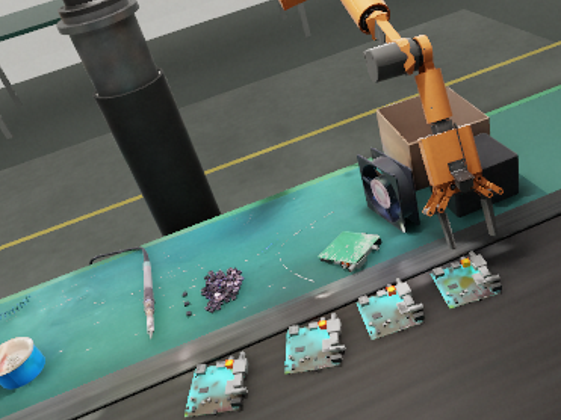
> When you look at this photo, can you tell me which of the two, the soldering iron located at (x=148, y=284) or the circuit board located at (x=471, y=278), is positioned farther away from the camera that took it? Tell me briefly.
My answer is the soldering iron.
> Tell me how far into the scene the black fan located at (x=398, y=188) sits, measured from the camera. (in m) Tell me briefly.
About 1.027 m.
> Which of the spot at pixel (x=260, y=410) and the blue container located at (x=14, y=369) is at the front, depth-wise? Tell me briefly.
Closer: the spot at pixel (x=260, y=410)
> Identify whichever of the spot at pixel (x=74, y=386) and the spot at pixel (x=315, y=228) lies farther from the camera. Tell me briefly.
The farther one is the spot at pixel (x=315, y=228).
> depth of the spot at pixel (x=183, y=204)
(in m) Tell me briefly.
Somewhere near 1.335 m.
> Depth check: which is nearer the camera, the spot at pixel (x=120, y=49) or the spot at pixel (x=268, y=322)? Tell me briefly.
I'd say the spot at pixel (x=268, y=322).
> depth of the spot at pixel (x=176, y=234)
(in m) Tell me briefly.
It's roughly 1.303 m from the lens.
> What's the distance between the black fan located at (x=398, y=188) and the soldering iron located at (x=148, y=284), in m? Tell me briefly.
I get 0.529 m.
